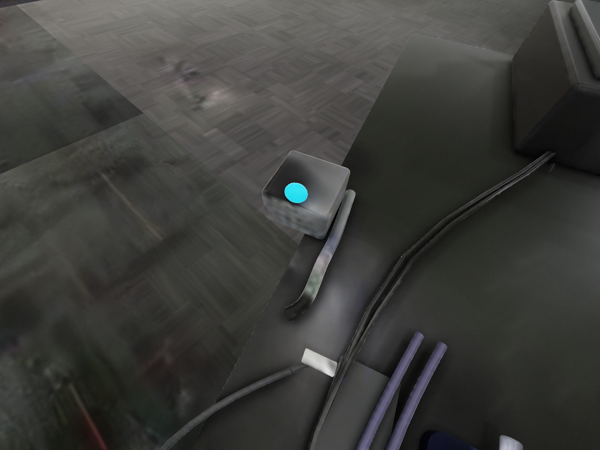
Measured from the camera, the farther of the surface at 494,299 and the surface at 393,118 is the surface at 393,118.
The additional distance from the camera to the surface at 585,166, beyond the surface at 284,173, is 2.9 inches.
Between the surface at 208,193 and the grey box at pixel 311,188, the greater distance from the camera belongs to the surface at 208,193.
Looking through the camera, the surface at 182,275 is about 40.3 inches away.
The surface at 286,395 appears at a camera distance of 7.6 inches.
